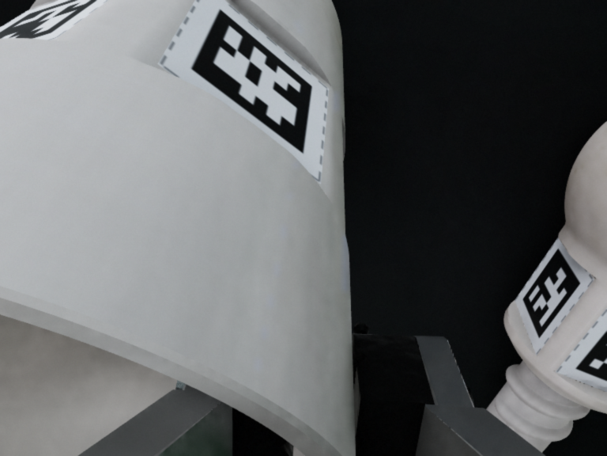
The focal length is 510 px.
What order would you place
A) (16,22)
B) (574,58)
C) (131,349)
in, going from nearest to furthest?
(131,349) < (16,22) < (574,58)

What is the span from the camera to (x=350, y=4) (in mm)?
149

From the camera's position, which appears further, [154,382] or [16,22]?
[154,382]

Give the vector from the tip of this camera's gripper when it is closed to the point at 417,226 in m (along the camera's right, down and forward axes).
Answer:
(0.034, -0.023, 0.083)

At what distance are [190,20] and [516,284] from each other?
0.139m

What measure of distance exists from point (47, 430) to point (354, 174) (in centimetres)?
10.8

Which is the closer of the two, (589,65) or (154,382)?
(154,382)

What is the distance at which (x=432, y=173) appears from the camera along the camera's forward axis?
161 mm

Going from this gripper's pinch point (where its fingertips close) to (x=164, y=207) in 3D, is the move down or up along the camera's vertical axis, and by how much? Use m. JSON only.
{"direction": "up", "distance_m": 0.024}

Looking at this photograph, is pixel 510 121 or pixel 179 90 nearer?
pixel 179 90

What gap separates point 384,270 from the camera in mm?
173

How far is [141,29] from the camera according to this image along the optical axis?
0.065 metres

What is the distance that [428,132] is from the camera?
157mm

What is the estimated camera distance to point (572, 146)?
0.154 metres

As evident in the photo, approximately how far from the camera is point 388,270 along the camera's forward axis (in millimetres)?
173

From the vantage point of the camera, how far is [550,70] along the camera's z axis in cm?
14.8

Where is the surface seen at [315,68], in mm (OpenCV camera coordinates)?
(2, -28, 91)

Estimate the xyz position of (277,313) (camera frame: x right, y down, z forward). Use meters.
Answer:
(-0.003, 0.008, 0.050)

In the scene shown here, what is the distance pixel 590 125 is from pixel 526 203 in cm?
2.9

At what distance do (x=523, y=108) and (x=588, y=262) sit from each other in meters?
0.051

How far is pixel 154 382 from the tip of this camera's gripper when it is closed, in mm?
45

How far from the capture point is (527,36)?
0.146 metres

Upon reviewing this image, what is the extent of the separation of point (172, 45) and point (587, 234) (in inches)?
4.24

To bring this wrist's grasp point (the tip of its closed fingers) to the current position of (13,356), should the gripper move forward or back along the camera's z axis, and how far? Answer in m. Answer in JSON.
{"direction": "forward", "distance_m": 0.019}

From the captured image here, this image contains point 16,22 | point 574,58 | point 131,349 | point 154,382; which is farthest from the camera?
point 574,58

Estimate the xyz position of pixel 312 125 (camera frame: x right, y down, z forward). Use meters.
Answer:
(0.001, -0.016, 0.080)
